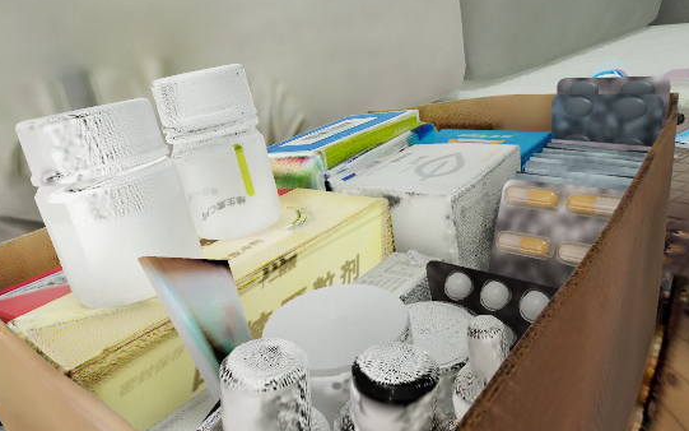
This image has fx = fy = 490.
| nearest pick (the pill blister pack at pixel x=609, y=116, the white pill bottle at pixel x=99, y=231) | white pill bottle |
| range to the cardboard medicine box at pixel x=566, y=388 (centimetres) | 10 |
| depth reading for the surface at x=70, y=91 (centimetres) | 42 |
| closer to camera (the surface at x=454, y=116 vs the surface at x=110, y=283) | surface at x=110, y=283 |
| camera-to-surface at x=344, y=135 distance (centimetres) | 26 |
| viewer distance to the surface at x=641, y=240 (centimetres) | 15 |
| the pill blister pack at pixel x=609, y=116–the white pill bottle at pixel x=99, y=231 distance (centimetres) | 24 |
